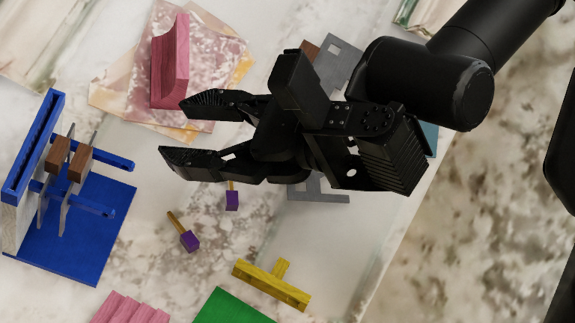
- Tell me whether the spot at column 366, row 104 is closer to the camera than the pink curved block seen at column 172, row 45.
(A) No
(B) Yes
- B
- Which lies at the greater depth: the ovolo knife seen at column 61, row 149 or the beige orange slab seen at column 116, row 81?
(A) the beige orange slab
(B) the ovolo knife
- A
- Guess how far the cove knife seen at column 82, row 155 is from the lens.
(A) 3.21m
(B) 1.47m
(C) 2.18m
- B
- How far does the ovolo knife seen at column 61, row 149 sit from the wedge seen at column 187, row 238?
(A) 0.09m
(B) 0.21m
- B
